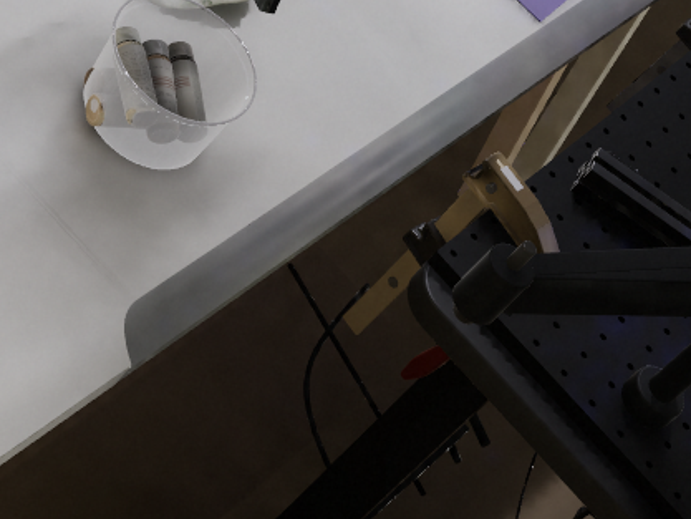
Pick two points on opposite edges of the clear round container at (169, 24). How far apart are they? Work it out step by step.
Physical size ≈ 12.6 cm
Edges: (103, 139), (222, 20)
Size in pixels = √((222 - 103)² + (139 - 20)²) = 168 px
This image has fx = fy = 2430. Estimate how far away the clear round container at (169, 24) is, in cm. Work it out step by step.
Depth = focal length · physical size / size in pixels = 2430 · 12.6 / 168 = 182.2 cm
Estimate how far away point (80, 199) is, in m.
1.697
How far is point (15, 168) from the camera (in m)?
1.685
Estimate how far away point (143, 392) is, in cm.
257.0
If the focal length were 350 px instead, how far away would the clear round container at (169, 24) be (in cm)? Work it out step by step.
Depth = focal length · physical size / size in pixels = 350 · 12.6 / 168 = 26.2 cm
